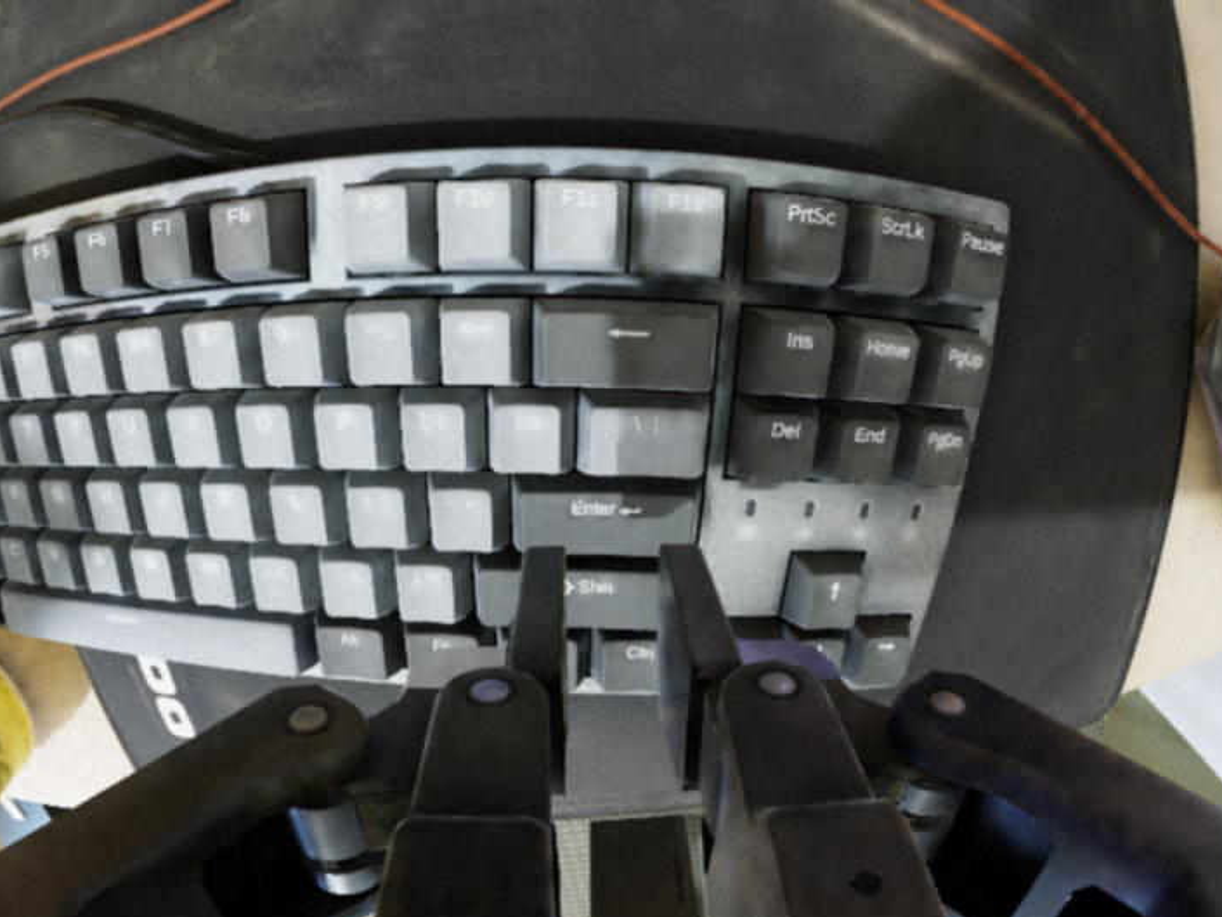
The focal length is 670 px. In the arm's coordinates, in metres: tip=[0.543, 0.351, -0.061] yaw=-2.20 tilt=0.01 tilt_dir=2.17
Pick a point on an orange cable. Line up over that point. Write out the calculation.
Orange cable: pixel (1032, 66)
Spot straight below the gripper: (605, 530)
Offset right in the image ~ 0.115 m
Offset up in the image ~ 0.122 m
Image right, in the arm's axes = (cos(yaw), sin(yaw)) = (cos(-2.20), sin(-2.20)) = (-0.589, -0.808)
Image up, in the arm's axes = (-sin(yaw), cos(yaw)) = (0.808, -0.589)
Move = offset right * image right + offset up * image up = 0.115 * (-0.589, -0.808) + 0.122 * (0.808, -0.589) = (0.031, -0.165) m
New position = tip + move = (0.543, 0.351) + (0.031, -0.165) = (0.574, 0.186) m
Length of the move = sqrt(0.031**2 + (-0.165)**2) = 0.168 m
Already lined up (within 0.02 m)? 0.168 >= 0.02, so no
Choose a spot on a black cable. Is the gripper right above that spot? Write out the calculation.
Black cable: pixel (89, 115)
Spot straight below the gripper: (605, 530)
Offset right in the image ~ -0.137 m
Offset up in the image ~ 0.109 m
Image right, in the arm's axes = (cos(yaw), sin(yaw)) = (cos(-2.20), sin(-2.20)) = (-0.589, -0.808)
Image up, in the arm's axes = (-sin(yaw), cos(yaw)) = (0.808, -0.589)
Move = offset right * image right + offset up * image up = -0.137 * (-0.589, -0.808) + 0.109 * (0.808, -0.589) = (0.169, 0.046) m
New position = tip + move = (0.543, 0.351) + (0.169, 0.046) = (0.712, 0.397) m
Length of the move = sqrt(0.169**2 + 0.046**2) = 0.175 m
Lined up (within 0.02 m)? 0.175 >= 0.02, so no
